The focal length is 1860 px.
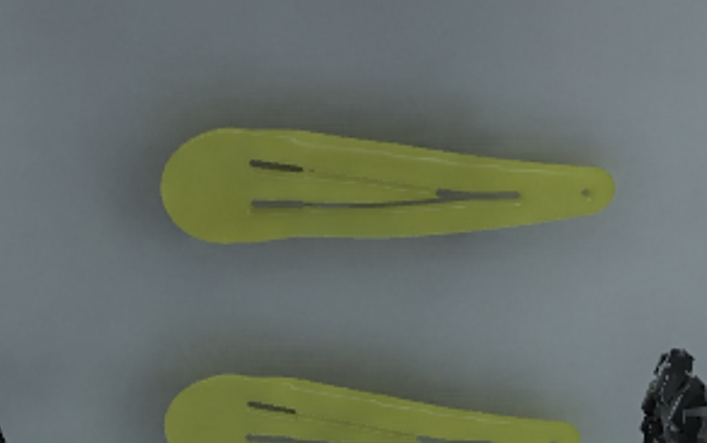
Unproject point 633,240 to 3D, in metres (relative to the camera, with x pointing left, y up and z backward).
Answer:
(-0.029, -0.002, -0.191)

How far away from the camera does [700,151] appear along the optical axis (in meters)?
0.185

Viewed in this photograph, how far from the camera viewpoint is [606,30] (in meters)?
0.179

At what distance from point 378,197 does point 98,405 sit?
0.044 m

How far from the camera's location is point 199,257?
195 millimetres

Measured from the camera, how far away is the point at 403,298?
19.6 cm

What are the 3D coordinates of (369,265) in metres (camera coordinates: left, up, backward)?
(-0.002, -0.005, -0.194)

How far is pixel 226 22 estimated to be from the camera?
0.182 meters

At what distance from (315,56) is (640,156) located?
0.111ft

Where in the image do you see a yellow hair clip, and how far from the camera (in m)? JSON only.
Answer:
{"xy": [376, 170], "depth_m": 0.183}

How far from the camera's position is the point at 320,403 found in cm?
19.8

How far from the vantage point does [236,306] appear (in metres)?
0.198

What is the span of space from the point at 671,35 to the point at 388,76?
28 mm

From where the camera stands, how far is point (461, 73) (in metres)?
0.182
